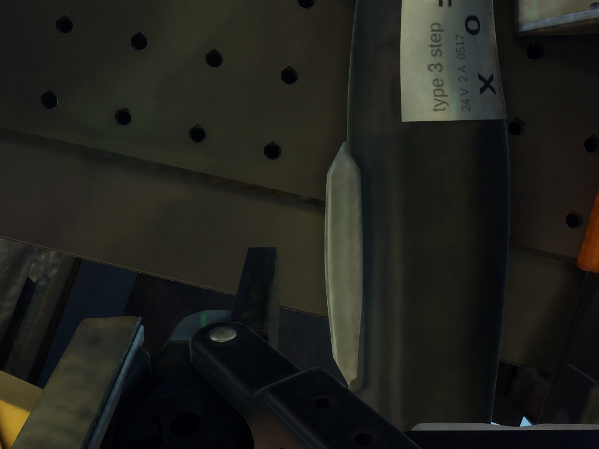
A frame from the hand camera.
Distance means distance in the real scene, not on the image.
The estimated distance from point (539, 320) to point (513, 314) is 0.4 in.
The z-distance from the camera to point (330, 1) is 8.5 in.
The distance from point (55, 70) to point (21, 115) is 0.8 in.
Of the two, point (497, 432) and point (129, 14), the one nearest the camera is point (497, 432).
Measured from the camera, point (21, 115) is 8.7 in away.
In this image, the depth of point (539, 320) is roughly 9.1 in.
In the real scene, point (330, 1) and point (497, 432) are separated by 6.3 in, point to point.
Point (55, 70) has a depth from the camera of 8.6 in.
